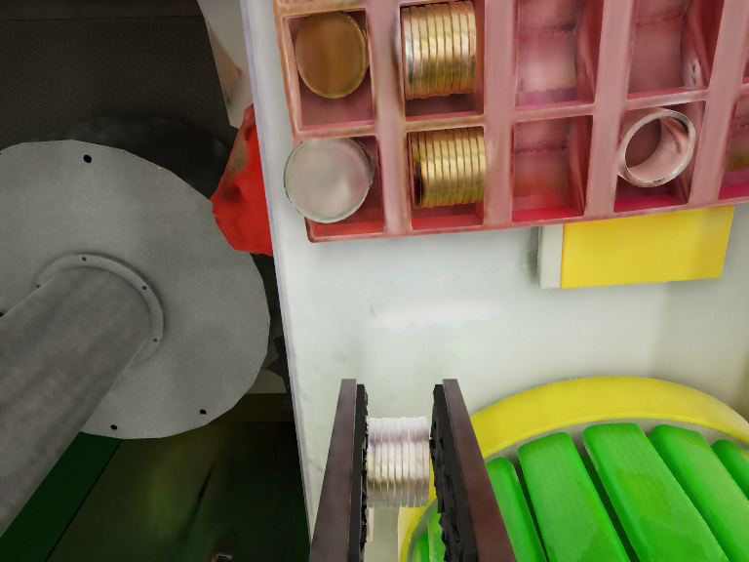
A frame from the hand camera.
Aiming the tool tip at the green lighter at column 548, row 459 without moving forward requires 2.0 in to the right and 1.2 in down.
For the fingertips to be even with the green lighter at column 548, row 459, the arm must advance 0.7 in.
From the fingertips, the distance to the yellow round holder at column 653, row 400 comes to 3.8 in.
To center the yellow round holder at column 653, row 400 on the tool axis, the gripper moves 3.5 in to the right and 0.8 in down.
